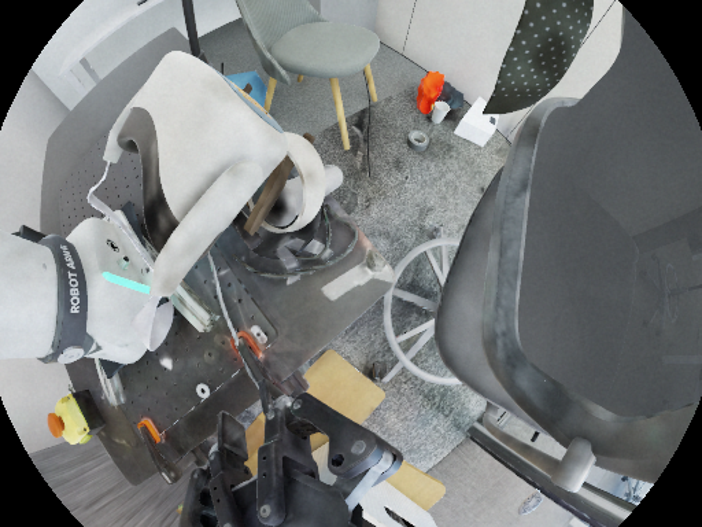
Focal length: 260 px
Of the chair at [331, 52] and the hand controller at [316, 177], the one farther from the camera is the chair.
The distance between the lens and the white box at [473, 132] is 122 cm.
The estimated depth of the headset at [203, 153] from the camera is 12 cm.
